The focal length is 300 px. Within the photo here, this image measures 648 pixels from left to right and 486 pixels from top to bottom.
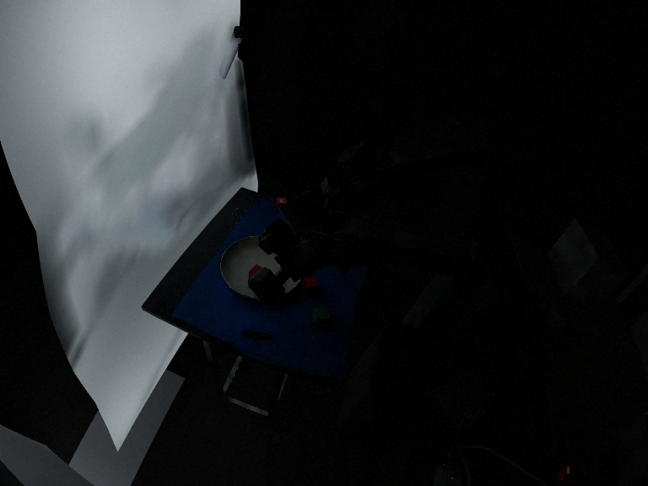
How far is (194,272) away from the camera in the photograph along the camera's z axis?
0.68 m

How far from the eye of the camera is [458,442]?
69.8 cm

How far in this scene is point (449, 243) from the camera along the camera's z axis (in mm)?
387

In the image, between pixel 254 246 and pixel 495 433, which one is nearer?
pixel 495 433

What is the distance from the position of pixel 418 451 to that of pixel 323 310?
55.8cm

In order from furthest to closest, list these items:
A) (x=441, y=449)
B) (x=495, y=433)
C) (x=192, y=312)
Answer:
(x=441, y=449) > (x=192, y=312) > (x=495, y=433)

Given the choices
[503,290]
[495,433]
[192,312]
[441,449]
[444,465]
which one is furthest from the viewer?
[441,449]

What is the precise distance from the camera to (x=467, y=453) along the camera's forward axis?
0.71 m

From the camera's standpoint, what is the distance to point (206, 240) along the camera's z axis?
29.93 inches

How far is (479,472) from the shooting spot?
2.167ft

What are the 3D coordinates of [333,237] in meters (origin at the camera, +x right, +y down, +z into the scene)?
(0.014, -0.008, 0.438)

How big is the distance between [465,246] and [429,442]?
69.9 cm

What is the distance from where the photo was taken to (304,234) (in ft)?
1.58

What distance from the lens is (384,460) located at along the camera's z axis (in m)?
0.92

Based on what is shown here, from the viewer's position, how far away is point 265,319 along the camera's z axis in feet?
2.08

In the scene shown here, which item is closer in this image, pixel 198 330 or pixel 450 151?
pixel 198 330

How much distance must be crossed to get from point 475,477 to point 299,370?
2.274 ft

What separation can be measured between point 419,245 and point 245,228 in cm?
55.2

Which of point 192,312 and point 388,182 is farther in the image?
point 388,182

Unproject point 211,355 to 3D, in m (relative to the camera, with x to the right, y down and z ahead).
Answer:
(-0.322, 0.322, 0.789)

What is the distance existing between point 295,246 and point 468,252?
0.29 m

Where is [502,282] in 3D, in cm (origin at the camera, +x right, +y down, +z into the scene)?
(25.5, 5.6, 38.0)

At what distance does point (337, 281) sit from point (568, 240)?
1.05 meters
